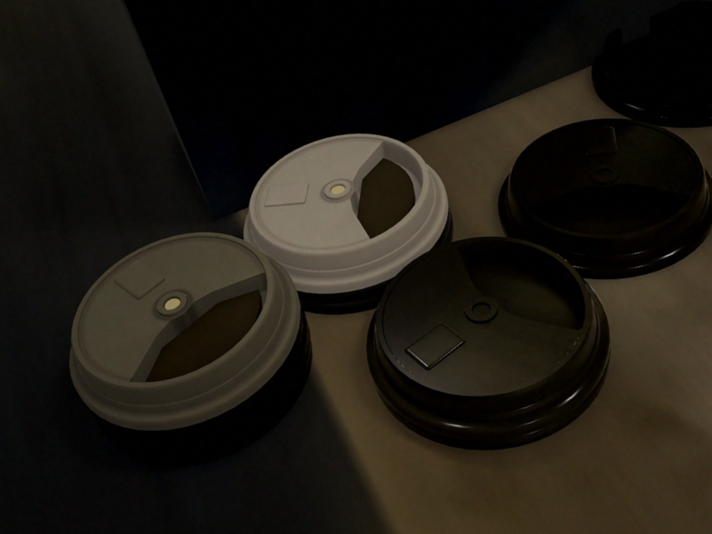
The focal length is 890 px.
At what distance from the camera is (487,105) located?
0.460 m

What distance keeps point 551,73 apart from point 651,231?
139 mm

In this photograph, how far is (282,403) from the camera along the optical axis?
1.117 ft

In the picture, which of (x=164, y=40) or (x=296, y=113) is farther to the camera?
(x=296, y=113)

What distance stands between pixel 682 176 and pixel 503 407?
0.139 metres

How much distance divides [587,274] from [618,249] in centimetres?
1.6

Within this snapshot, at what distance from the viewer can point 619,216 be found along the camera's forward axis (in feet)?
1.245

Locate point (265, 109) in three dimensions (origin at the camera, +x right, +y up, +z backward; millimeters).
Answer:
(-42, 73, -412)

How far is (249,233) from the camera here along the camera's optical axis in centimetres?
40.0

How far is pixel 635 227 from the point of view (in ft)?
1.223

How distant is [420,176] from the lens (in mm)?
395

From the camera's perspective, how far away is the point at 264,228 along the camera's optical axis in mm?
384

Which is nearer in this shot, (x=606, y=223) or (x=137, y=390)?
(x=137, y=390)

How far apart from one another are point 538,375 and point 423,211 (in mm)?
97

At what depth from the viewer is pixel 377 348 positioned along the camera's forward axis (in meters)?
0.338

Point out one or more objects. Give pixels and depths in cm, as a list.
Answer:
- lid [194,386]: 31.6 cm

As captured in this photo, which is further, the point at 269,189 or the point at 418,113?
the point at 418,113

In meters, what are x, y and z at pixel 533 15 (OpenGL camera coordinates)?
(0.087, 0.124, -0.436)
